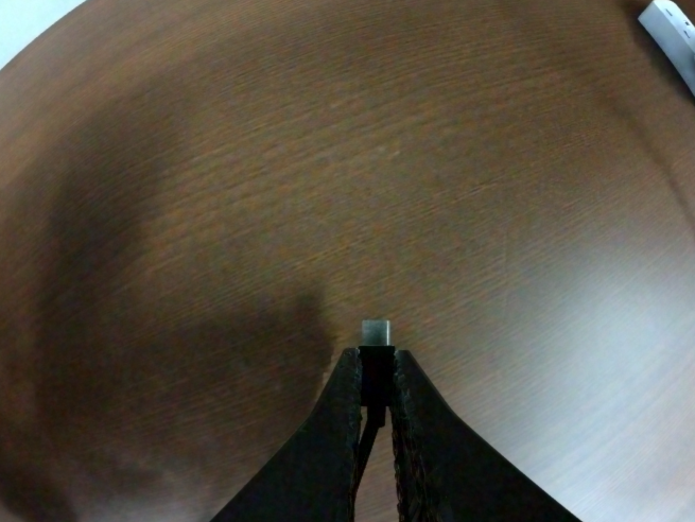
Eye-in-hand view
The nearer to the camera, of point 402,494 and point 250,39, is point 402,494.
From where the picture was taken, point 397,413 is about 7.7 centimeters away.
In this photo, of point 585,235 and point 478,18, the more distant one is point 478,18.
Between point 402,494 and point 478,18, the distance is 21.4 centimeters.
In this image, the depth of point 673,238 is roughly 12.8 centimeters.
